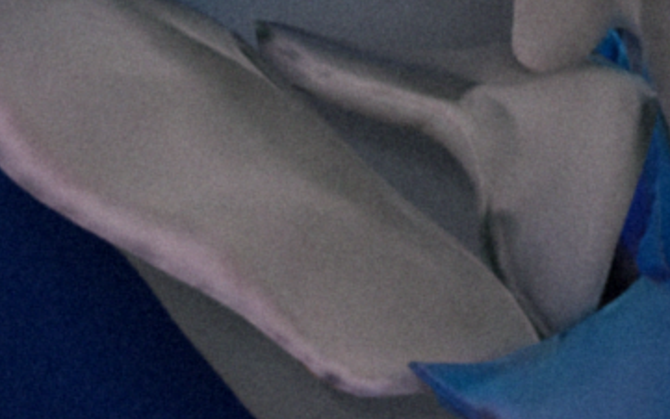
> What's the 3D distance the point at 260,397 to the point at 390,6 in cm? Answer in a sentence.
A string stretched from the point at 260,397 to the point at 390,6 would measure 17.8cm.
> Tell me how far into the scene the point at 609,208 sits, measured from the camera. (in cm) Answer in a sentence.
The point at 609,208 has a depth from the camera of 82.0cm.
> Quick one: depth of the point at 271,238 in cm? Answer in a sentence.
From the viewpoint of this photo, the point at 271,238 is 69.1cm away.
